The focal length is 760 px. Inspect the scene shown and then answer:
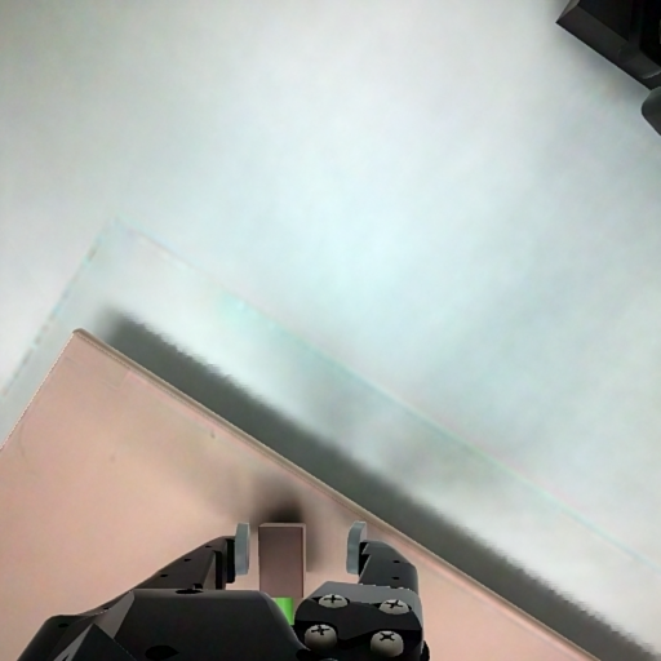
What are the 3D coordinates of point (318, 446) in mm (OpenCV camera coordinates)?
(-4, 34, 224)

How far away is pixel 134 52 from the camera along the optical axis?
208mm

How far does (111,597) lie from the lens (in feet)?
0.695

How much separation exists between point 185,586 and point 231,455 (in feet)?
0.170

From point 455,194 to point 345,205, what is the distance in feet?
0.101

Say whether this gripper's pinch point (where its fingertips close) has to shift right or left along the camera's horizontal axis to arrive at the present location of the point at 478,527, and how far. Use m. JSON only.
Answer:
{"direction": "right", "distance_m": 0.051}

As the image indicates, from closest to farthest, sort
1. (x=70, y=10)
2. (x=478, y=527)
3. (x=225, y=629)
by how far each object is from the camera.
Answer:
(x=225, y=629) → (x=70, y=10) → (x=478, y=527)

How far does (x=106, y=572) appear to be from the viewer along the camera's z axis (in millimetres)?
211

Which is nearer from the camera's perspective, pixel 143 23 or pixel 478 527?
pixel 143 23

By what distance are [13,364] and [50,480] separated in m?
0.037

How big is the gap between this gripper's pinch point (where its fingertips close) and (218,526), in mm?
25

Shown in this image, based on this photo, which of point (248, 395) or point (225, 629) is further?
point (248, 395)

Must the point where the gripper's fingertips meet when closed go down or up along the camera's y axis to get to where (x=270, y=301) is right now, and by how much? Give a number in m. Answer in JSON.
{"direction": "up", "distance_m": 0.065}

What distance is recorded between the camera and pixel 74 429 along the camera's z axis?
20.5 centimetres

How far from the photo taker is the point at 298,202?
214 mm

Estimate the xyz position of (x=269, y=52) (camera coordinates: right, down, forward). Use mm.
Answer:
(-17, -76, 208)

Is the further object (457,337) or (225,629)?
(457,337)

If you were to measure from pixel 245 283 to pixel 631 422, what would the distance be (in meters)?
0.120

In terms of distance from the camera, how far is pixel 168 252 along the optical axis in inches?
8.48

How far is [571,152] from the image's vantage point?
21.3cm

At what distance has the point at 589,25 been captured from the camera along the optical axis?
19.7cm

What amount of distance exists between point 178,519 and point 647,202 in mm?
157

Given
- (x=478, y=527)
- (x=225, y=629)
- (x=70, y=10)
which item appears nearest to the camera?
(x=225, y=629)

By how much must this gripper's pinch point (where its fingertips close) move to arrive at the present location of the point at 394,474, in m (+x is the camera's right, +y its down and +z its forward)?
(0.026, -0.015, 0.024)

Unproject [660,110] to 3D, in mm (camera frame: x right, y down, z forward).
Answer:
(70, -47, 162)

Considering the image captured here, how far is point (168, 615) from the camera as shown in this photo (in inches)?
4.61

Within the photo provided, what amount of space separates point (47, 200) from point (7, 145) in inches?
0.72
